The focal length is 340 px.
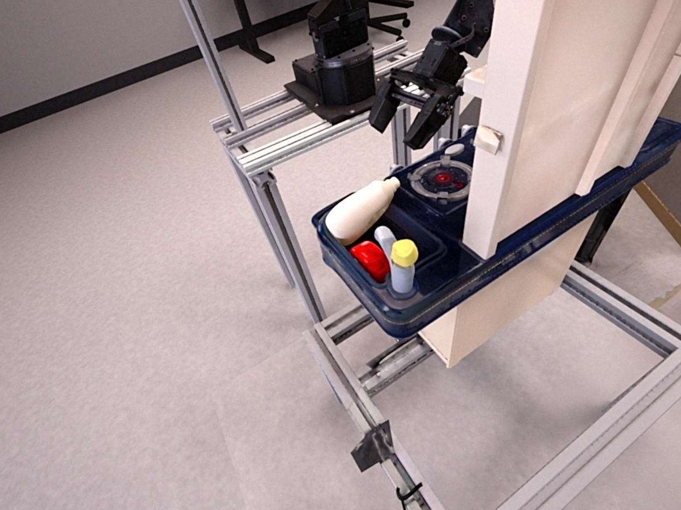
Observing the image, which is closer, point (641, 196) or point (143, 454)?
point (143, 454)

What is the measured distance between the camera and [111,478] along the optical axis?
0.769m

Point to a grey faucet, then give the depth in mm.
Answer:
(403,253), 295 mm

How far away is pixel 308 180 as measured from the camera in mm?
1416

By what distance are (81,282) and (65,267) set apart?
149 millimetres

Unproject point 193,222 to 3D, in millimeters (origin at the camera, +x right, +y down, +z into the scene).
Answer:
(-596, -132, 1360)

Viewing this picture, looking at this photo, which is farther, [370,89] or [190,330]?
[190,330]

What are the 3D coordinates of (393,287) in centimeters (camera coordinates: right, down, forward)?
(5.2, 3.1, 33.2)

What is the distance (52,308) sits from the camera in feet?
3.849

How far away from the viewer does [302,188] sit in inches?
54.48

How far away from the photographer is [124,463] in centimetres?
78.6

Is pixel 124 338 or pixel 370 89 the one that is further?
pixel 124 338

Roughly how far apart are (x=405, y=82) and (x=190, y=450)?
2.851ft

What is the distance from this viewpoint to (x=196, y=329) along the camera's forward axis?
100.6cm

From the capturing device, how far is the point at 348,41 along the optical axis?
544mm

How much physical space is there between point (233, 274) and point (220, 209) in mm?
387

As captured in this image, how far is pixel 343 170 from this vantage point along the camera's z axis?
1.418 metres

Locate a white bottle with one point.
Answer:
(354, 214)

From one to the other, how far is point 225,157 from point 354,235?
1.470 meters
